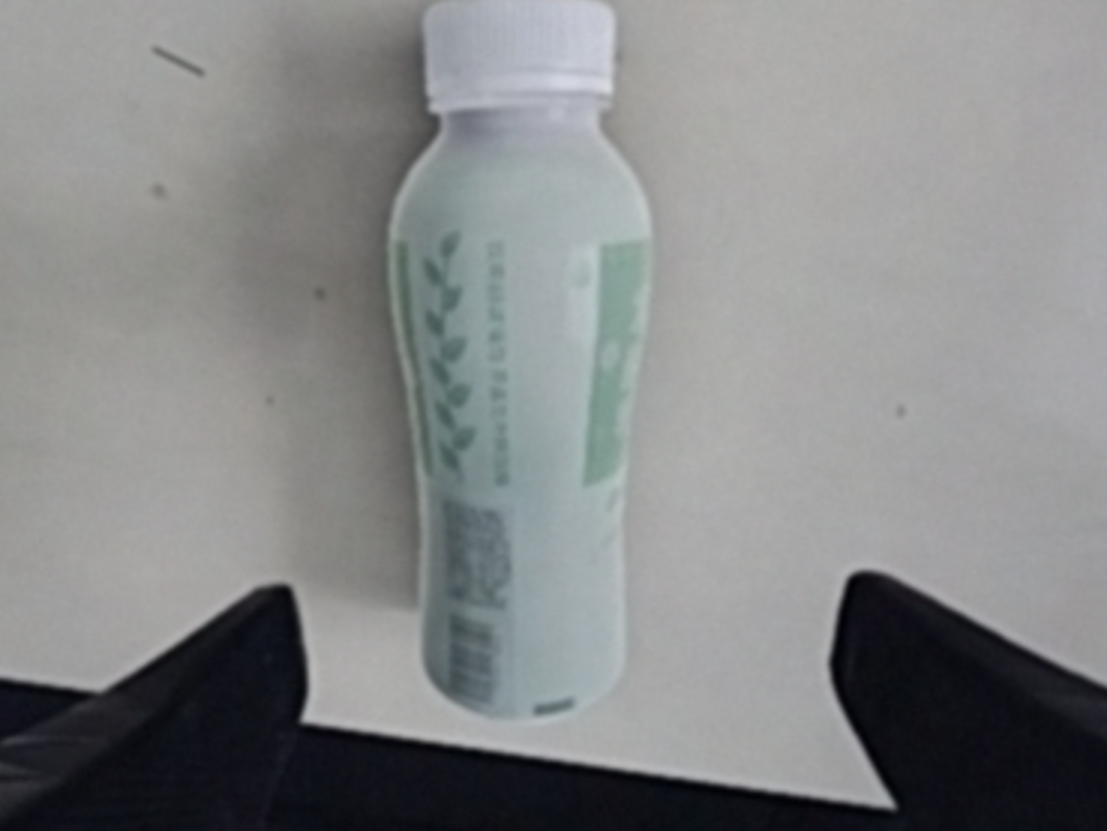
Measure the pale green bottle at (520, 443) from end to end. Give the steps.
True span ≈ 15.3 cm
Opposite edges: (520, 69), (520, 723)
Span in pixels = 723 - 69 = 654 px
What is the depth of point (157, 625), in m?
0.256
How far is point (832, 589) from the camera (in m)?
0.249
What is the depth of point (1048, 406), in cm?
21.9
